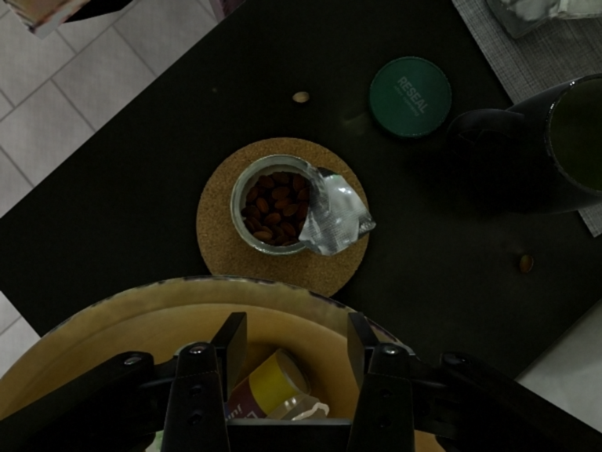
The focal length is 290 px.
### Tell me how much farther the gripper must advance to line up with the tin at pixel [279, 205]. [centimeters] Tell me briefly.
About 13.0 cm along the axis.

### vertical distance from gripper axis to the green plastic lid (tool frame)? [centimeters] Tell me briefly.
18.0 cm up in the wrist view.

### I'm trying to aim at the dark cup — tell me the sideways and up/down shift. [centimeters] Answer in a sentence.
Shift 17.3 cm to the right and 11.0 cm up.

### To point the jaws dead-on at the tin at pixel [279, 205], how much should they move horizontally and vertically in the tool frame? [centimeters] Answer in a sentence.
Aligning the claw with the tin at pixel [279, 205] in the end effector's frame takes 1.8 cm to the left and 6.3 cm up.

